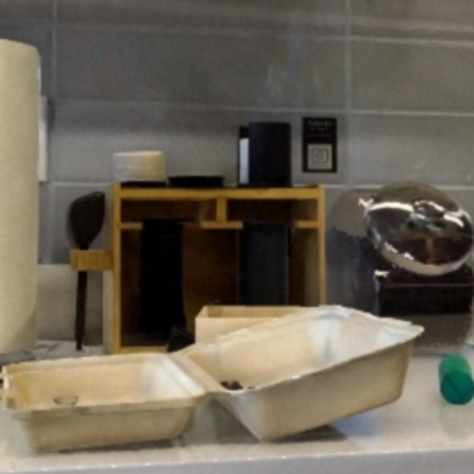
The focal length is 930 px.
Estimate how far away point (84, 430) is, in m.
0.624
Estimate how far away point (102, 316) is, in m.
1.182
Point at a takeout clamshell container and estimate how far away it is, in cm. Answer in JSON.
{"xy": [119, 393], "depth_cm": 81.7}
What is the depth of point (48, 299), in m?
1.171
